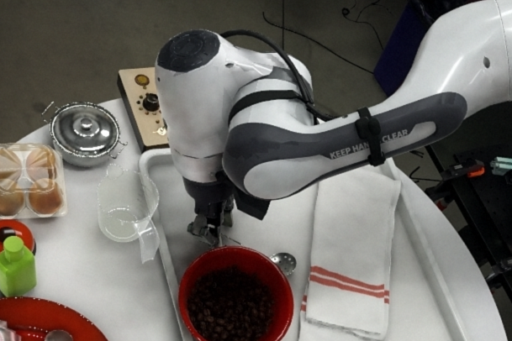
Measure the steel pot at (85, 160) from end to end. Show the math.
Physical size ≈ 10.2 cm
Opposite edges: (72, 102), (99, 164)
Size in the image = √((99 − 72)² + (164 − 102)²) = 68 px
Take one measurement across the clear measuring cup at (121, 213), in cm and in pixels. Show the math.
Physical size ≈ 7.6 cm
Opposite edges: (98, 214), (153, 213)
Size in the image = √((153 − 98)² + (214 − 213)²) = 55 px
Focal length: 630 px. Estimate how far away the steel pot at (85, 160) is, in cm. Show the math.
Depth = focal length × physical size ÷ size in the image = 630 × 10.2 ÷ 68 = 94.5 cm
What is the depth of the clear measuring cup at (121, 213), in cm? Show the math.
Depth = focal length × physical size ÷ size in the image = 630 × 7.6 ÷ 55 = 87.1 cm
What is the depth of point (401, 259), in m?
1.07
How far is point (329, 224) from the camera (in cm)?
103.0
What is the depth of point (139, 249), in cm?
91.2
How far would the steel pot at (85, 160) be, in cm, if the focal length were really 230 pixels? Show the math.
Depth = focal length × physical size ÷ size in the image = 230 × 10.2 ÷ 68 = 34.5 cm
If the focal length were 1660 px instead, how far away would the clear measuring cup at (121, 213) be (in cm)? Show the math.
Depth = focal length × physical size ÷ size in the image = 1660 × 7.6 ÷ 55 = 229.4 cm
